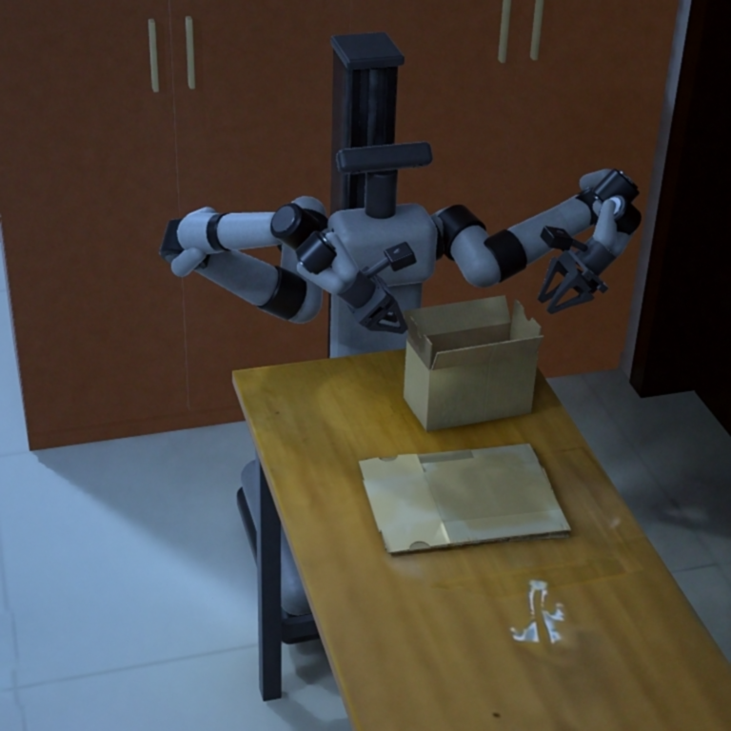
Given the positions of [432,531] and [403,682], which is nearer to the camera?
[403,682]

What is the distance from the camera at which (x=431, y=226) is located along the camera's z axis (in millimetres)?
2722

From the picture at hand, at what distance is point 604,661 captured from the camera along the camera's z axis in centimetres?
205.3

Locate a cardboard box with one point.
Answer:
[462, 375]

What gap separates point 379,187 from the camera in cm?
268.3

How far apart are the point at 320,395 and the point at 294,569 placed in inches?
22.67

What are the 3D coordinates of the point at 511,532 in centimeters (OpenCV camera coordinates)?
(22.9, 26.2, 225.8)

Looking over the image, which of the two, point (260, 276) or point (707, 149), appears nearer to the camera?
point (260, 276)

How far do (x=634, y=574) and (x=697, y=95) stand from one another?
5.199 ft

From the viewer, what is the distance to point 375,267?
2.330 metres

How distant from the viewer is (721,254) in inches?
145.38

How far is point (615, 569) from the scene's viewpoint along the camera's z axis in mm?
2215

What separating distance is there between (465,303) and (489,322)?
54 mm

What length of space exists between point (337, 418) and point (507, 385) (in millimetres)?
302

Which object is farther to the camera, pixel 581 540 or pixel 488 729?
pixel 581 540

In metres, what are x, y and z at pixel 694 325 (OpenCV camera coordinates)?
(0.870, -0.104, 3.813)

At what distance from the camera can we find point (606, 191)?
247.8 cm

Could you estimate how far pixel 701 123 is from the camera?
11.350ft
